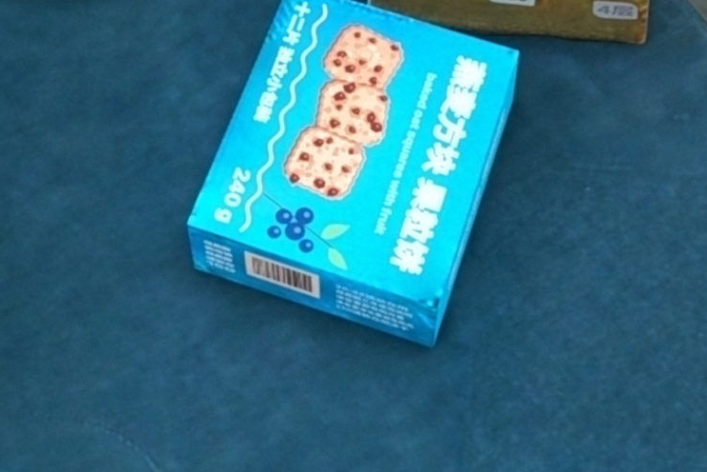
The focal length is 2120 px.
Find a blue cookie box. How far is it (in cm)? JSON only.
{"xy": [323, 119], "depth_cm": 112.0}
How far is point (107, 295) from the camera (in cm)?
112.5
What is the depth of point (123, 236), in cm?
114.1
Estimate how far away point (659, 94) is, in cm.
119.9
